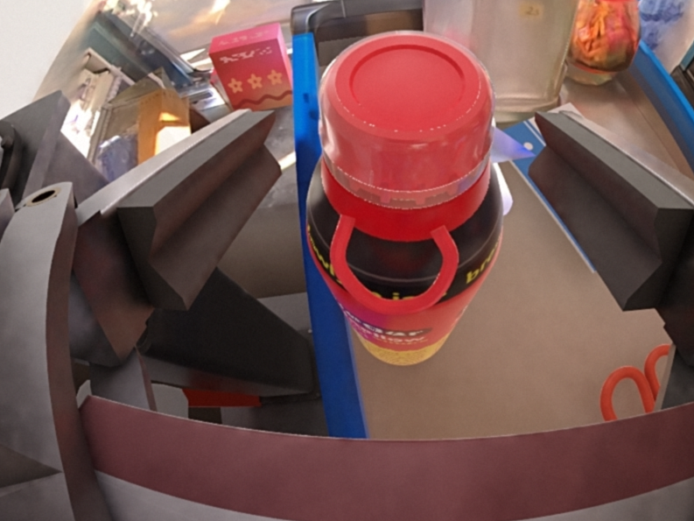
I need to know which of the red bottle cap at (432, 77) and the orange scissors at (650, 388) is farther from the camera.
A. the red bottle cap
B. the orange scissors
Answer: B.
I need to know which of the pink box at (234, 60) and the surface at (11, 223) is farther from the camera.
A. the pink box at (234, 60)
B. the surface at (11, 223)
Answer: A.
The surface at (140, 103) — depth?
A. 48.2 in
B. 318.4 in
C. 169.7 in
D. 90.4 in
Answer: A.
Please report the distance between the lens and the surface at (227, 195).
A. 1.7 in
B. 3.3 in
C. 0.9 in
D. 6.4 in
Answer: B.
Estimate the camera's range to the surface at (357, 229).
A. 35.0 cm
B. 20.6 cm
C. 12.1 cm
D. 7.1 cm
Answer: C.
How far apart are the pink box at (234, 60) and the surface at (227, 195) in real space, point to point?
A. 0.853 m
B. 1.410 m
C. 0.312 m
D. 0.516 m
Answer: B.
